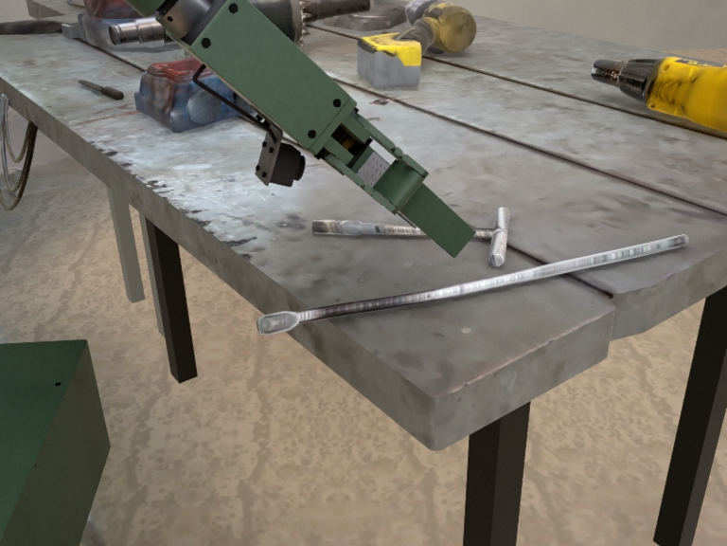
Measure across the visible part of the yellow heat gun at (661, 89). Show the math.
Real size ≈ 6.3 cm
Endpoints: (655, 109), (672, 57)
Size in the image = √((672 - 655)² + (109 - 57)²) = 55 px
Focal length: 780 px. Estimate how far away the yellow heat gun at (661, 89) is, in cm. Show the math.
Distance from the camera = focal length · real size / size in the image = 780 · 6.3 / 55 = 89.3 cm
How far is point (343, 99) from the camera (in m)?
0.453
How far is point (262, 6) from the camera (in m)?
1.192
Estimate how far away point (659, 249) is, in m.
0.626
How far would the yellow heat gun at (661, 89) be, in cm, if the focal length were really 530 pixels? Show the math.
Distance from the camera = focal length · real size / size in the image = 530 · 6.3 / 55 = 60.7 cm
